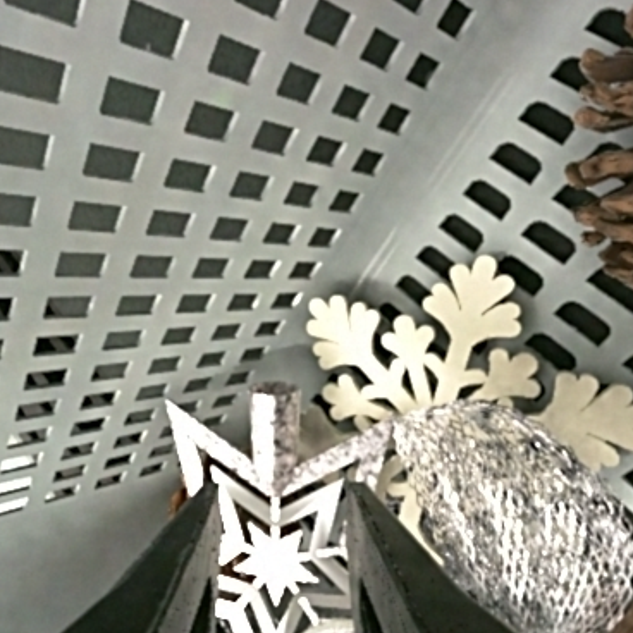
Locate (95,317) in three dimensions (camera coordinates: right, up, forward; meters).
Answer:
(-0.045, 0.000, 0.096)

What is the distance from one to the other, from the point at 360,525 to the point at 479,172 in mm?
80

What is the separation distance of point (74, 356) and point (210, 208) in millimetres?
43

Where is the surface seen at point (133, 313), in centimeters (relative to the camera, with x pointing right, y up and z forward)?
(-4.0, 0.1, 10.2)

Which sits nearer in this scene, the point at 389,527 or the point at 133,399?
the point at 389,527

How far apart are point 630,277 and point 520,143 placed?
4.3 centimetres

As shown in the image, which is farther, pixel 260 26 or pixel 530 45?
pixel 530 45

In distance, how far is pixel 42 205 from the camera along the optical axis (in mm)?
73

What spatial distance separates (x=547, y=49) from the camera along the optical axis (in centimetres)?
10.2

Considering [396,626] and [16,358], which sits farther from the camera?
[16,358]

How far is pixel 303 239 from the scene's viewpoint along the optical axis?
11.6cm

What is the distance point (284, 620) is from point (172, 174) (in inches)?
5.64

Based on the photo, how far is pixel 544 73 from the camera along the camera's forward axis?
103mm

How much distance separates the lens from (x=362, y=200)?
11.8 centimetres

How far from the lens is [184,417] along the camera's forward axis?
130 millimetres

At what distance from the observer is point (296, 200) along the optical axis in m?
0.147

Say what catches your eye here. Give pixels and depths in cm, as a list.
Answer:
- silver star ornament (282,563): 13.1 cm
- white snowflake ornament (344,334): 13.0 cm

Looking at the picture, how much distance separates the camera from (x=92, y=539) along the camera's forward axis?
15.5cm
